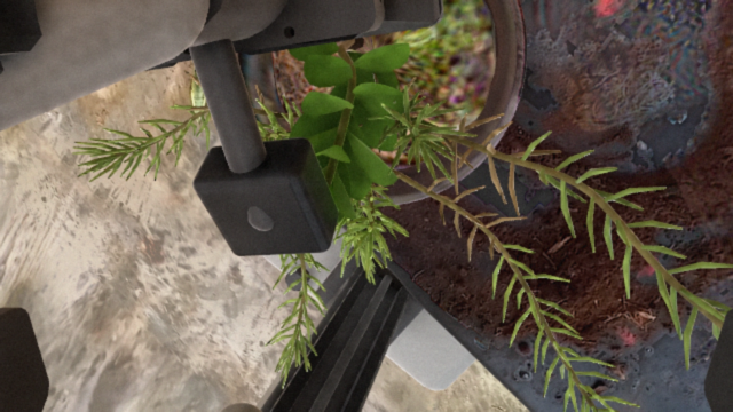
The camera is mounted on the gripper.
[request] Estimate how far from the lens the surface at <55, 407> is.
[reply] around 167.2 centimeters
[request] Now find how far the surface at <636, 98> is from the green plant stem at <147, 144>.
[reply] around 32.0 centimeters
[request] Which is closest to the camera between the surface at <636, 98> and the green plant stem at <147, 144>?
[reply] the green plant stem at <147, 144>
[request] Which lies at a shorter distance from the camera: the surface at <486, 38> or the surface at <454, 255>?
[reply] the surface at <486, 38>
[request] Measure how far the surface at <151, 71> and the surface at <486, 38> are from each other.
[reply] around 111.2 centimeters
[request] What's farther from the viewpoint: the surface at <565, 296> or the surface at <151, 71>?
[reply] the surface at <151, 71>
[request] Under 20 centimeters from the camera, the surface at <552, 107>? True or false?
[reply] false
